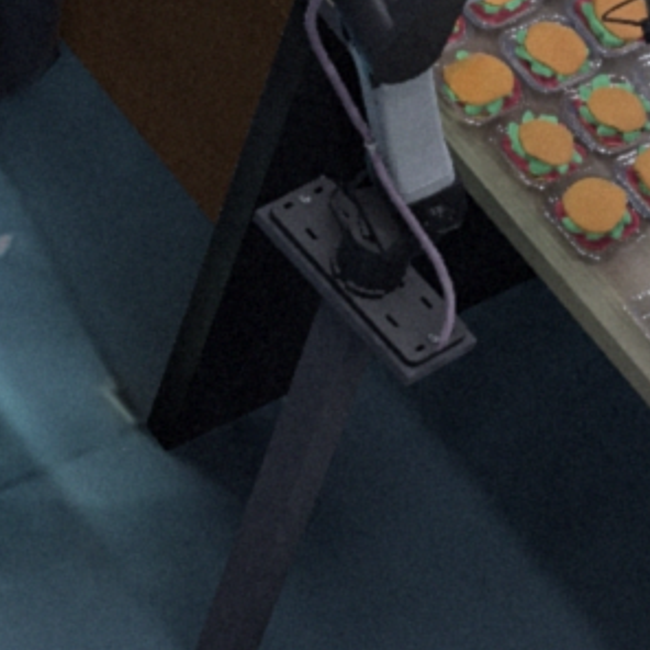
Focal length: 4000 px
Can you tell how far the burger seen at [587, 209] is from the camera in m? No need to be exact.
3.5 meters
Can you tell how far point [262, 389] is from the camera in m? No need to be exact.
4.2 meters
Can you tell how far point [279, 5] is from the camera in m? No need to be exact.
4.1 meters
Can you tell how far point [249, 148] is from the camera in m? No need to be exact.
3.9 meters
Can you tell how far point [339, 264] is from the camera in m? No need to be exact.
3.4 meters
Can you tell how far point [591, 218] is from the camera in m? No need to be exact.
3.5 meters
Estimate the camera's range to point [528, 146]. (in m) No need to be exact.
3.6 meters
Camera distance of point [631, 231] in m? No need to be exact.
3.5 meters
